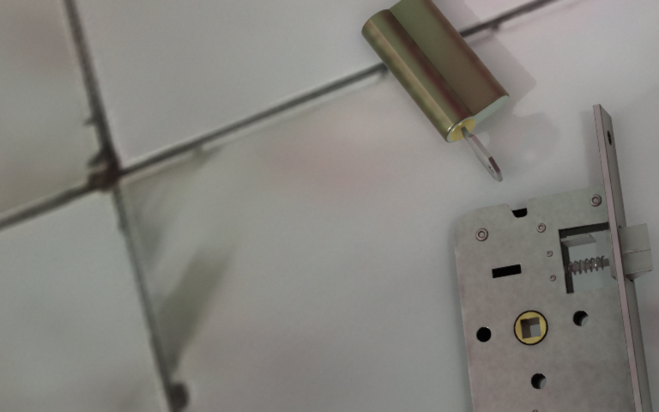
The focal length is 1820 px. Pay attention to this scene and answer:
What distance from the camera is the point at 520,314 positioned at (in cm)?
72.5

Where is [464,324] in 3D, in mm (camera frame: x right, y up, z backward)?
(54, -48, -733)

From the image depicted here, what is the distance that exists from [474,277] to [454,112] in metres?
0.069

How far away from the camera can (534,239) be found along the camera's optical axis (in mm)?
730

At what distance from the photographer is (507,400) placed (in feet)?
2.361

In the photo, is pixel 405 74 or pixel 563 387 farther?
pixel 405 74

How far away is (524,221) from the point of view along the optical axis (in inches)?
28.88

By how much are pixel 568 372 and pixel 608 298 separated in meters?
0.033

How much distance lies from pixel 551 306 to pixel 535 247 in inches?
0.99

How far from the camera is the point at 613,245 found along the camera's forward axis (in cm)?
71.4

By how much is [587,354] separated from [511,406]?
36 millimetres

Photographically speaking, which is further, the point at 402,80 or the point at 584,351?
the point at 402,80

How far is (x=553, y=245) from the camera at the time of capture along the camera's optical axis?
72.7cm

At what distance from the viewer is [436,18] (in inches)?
30.41

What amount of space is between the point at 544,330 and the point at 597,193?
0.193 feet

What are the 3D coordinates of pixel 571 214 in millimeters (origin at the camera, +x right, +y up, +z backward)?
(97, -3, -727)

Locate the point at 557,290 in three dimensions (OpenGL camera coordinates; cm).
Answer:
(9.0, -3.4, -72.2)

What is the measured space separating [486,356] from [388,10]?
0.513 ft

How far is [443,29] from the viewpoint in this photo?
77.0 centimetres

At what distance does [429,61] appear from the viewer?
2.509 feet
